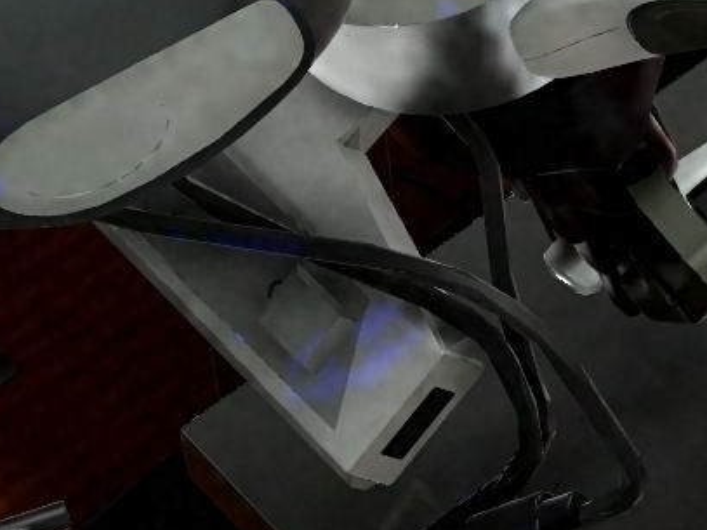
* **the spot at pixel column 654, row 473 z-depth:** 128.4 centimeters
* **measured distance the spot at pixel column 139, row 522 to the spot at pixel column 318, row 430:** 101.4 centimeters
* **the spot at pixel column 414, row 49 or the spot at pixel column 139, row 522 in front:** the spot at pixel column 414, row 49
